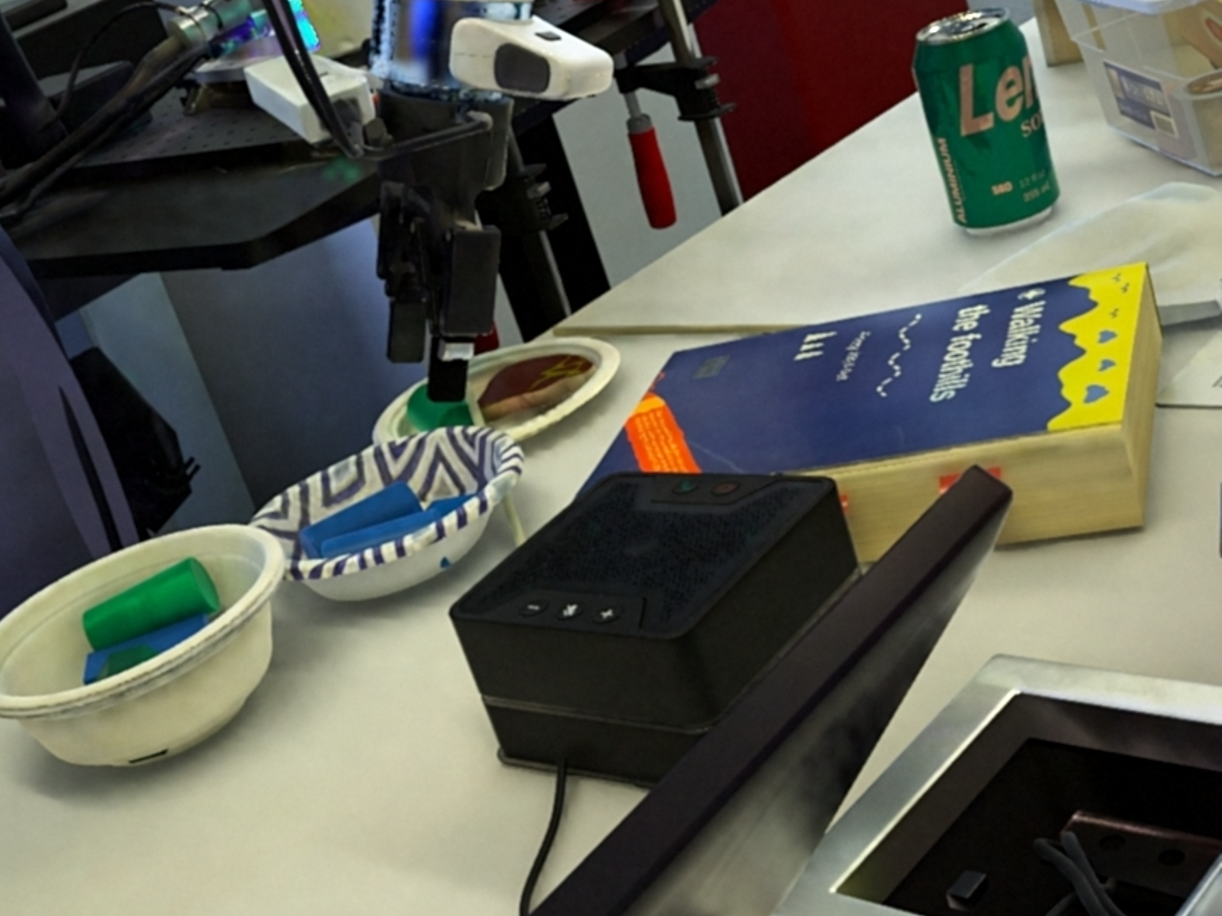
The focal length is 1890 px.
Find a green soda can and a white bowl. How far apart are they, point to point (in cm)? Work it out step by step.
Green soda can: pixel (981, 149), depth ≈ 109.4 cm
White bowl: pixel (209, 689), depth ≈ 83.6 cm
Gap across the image ≈ 49.3 cm
Depth gap = 109.4 - 83.6 = 25.8 cm
Total distance = √(gap across the image² + depth gap²) = √(49.3² + 25.8²) = 55.6 cm
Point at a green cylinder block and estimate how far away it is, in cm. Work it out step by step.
Position in the image: (185, 580)
Opposite edges: (88, 642), (211, 580)
Size in the image = √((211 - 88)² + (642 - 580)²) = 138 px
Physical size ≈ 6.5 cm
Depth = focal length × physical size / size in the image = 1890 × 6.5 / 138 = 89.0 cm
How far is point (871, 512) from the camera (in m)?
0.80
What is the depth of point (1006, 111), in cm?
108.6
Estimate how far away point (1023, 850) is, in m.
0.70
